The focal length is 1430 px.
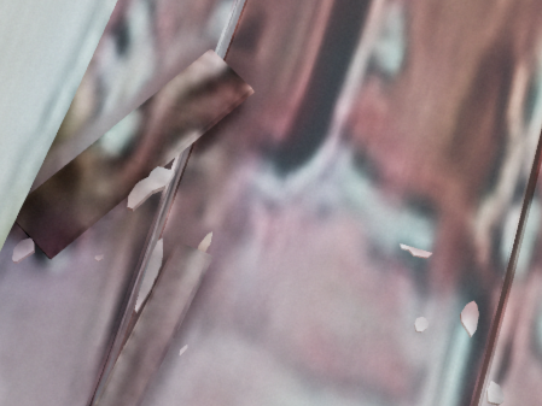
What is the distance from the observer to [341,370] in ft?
1.15

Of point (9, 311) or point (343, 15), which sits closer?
point (9, 311)

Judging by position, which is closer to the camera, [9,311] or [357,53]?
[9,311]

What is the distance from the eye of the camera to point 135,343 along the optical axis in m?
0.35

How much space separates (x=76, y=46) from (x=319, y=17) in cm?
7.3

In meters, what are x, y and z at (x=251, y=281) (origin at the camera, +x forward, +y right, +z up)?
(0.359, -0.005, -0.020)

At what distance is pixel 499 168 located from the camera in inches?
14.77

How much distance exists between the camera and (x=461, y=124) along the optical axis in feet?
1.25

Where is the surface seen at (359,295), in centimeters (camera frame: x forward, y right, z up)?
(36.0, 2.2, -2.3)

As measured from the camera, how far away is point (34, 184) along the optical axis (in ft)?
1.19

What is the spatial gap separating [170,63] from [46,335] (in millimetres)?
81

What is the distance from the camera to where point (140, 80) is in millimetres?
377

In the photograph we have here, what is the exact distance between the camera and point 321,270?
0.36 metres

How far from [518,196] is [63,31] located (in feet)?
0.41

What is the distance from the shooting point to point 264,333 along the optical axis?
0.35 metres

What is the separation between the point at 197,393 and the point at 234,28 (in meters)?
0.11
